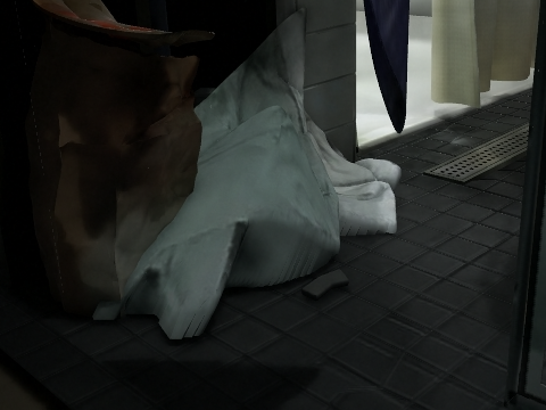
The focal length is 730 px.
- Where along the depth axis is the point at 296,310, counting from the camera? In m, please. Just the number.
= 0.756
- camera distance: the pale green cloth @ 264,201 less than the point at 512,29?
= yes
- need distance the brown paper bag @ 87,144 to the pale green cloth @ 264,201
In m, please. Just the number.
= 0.196
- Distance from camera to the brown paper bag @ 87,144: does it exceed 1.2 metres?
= no
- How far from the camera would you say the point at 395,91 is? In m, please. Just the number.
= 0.576
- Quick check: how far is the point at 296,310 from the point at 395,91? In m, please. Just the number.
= 0.277
